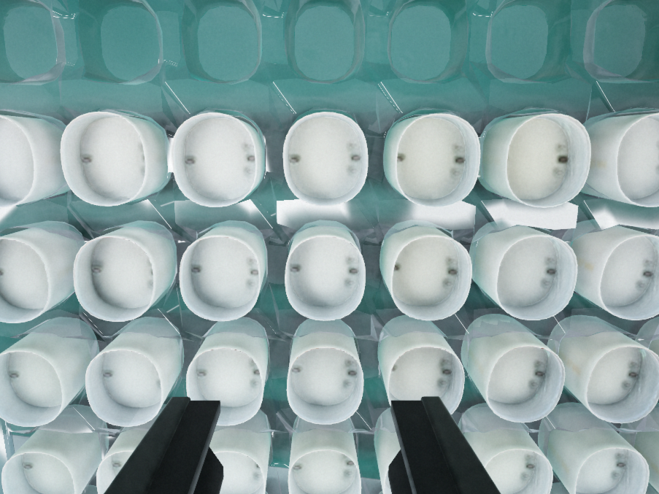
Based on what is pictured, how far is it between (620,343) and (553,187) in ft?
0.198

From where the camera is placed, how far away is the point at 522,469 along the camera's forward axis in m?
0.207

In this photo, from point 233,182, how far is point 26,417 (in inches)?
4.60

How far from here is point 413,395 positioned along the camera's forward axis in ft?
0.652

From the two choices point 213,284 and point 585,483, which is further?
point 585,483

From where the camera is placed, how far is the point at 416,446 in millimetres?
109

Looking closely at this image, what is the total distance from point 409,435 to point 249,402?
3.90 inches

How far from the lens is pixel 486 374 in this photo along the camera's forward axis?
18.7cm

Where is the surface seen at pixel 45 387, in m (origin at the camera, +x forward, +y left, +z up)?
(0.194, 0.108, -0.054)

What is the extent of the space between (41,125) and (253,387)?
12.0 centimetres

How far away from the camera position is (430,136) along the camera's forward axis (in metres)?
0.178

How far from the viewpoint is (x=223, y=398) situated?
19.7cm

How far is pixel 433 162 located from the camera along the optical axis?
180 mm

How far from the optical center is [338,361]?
0.195 m

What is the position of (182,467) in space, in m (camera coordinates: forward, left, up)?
(0.101, 0.029, -0.043)

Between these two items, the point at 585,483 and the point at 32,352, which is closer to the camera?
the point at 32,352
